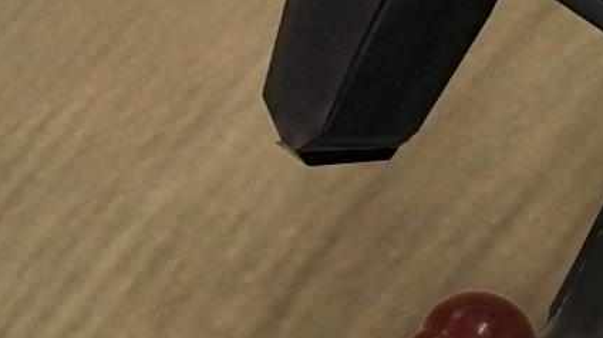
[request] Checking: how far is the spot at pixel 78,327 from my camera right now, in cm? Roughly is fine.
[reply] 50 centimetres
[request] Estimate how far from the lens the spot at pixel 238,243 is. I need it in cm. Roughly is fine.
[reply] 51 centimetres
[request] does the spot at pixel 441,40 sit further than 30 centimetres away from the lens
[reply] Yes
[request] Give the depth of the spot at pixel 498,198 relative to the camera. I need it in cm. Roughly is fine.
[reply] 51 centimetres
